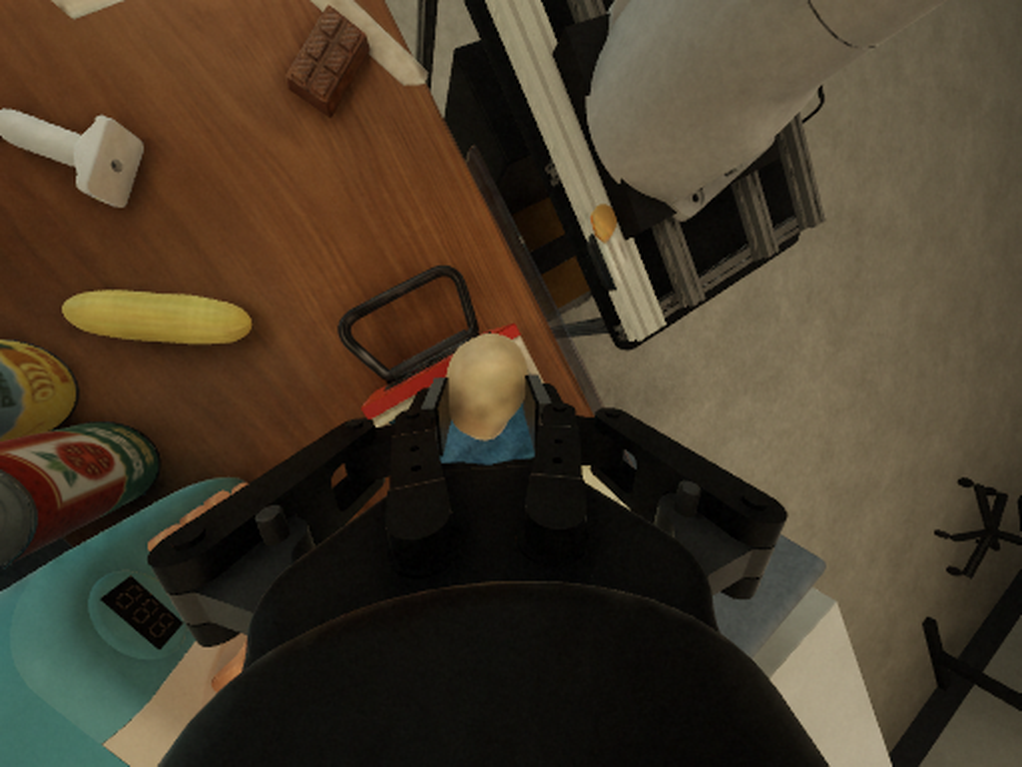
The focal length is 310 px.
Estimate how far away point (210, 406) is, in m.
0.233
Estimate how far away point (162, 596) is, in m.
0.143
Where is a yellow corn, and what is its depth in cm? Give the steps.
Location: (124, 306)
Edge pixels: (155, 341), (158, 294)
Apparent size = sqrt((158 - 155)^2 + (341 - 294)^2) = 47 px
True size: about 3.0 cm
Distance = focal length * true size / apparent size = 310 * 3.0 / 47 = 19.8 cm
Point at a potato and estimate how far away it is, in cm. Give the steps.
Location: (476, 400)
Edge pixels: (488, 334), (488, 438)
Apparent size = 438 - 334 = 104 px
True size: about 5.2 cm
Distance = focal length * true size / apparent size = 310 * 5.2 / 104 = 15.5 cm
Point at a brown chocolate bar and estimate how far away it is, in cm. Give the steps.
Location: (324, 50)
Edge pixels: (305, 101), (351, 23)
Apparent size = sqrt((351 - 305)^2 + (101 - 23)^2) = 91 px
True size: about 6.4 cm
Distance = focal length * true size / apparent size = 310 * 6.4 / 91 = 21.8 cm
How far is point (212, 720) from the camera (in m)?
0.026
